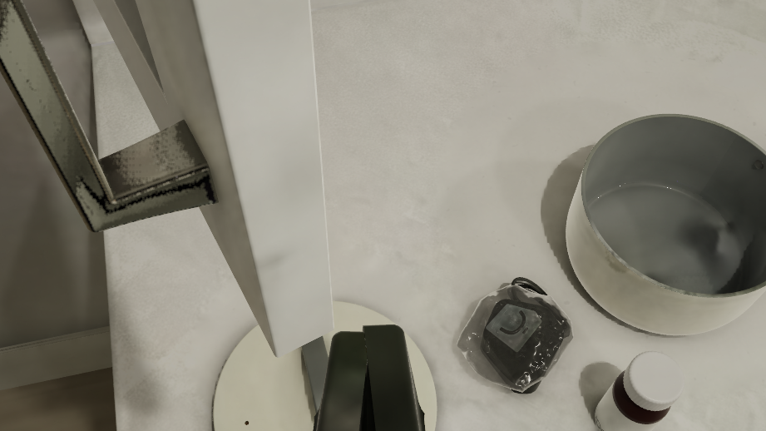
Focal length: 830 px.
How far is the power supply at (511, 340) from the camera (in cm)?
79.0
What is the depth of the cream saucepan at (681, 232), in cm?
82.2
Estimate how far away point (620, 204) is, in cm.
88.4
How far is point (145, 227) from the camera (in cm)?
87.2
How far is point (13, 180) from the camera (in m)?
1.21
